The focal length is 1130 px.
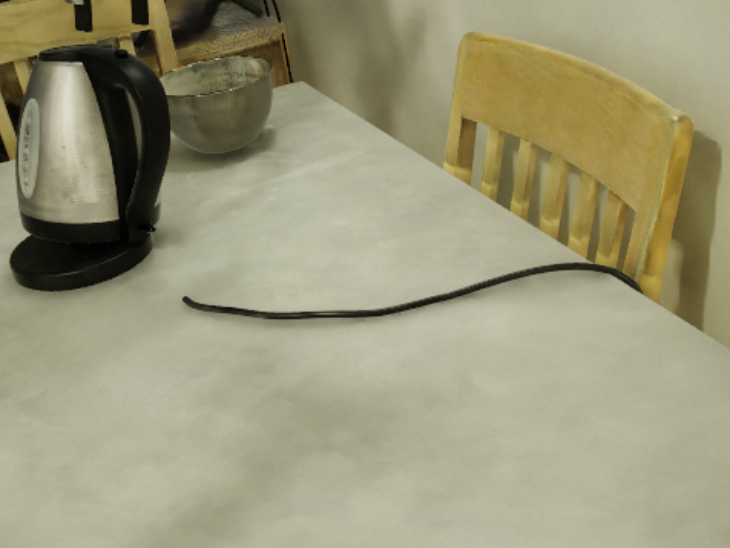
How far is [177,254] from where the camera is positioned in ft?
4.09

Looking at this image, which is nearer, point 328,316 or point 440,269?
point 328,316

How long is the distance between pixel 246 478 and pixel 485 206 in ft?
1.64

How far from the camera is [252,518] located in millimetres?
814

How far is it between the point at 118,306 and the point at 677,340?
0.55 meters

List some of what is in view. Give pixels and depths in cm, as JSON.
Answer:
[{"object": "bowl", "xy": [217, 117], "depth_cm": 145.3}, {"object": "wooden chair", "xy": [539, 95], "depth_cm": 125.1}]

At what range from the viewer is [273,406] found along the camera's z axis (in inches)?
37.11

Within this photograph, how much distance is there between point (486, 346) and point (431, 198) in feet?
1.10

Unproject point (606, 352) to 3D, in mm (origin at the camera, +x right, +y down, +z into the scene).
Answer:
(201, 65, 944)

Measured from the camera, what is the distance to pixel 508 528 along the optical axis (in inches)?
30.14

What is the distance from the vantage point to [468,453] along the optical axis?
2.778 ft

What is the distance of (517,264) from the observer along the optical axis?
1107mm

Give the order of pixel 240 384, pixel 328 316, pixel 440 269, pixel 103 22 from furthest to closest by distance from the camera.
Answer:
pixel 103 22 → pixel 440 269 → pixel 328 316 → pixel 240 384

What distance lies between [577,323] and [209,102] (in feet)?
2.12

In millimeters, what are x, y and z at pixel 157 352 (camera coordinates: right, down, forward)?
(-195, 73, 1053)

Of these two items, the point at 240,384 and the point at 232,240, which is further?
the point at 232,240

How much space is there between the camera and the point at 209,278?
117.9 centimetres

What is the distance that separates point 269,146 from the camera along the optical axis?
151.6cm
